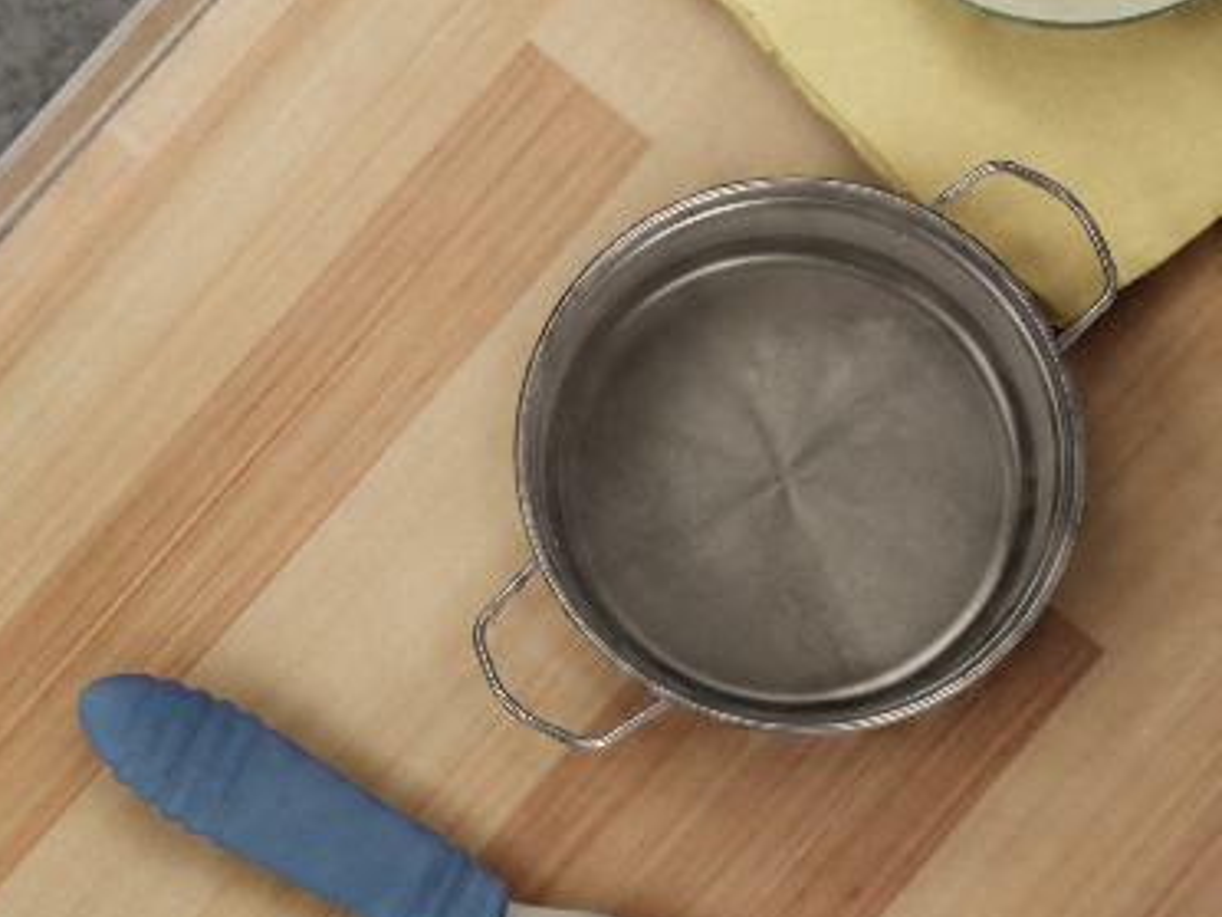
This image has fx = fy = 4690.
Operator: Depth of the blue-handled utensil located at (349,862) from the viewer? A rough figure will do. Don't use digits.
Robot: eighty-three centimetres
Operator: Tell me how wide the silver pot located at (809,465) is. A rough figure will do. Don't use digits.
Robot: ten centimetres
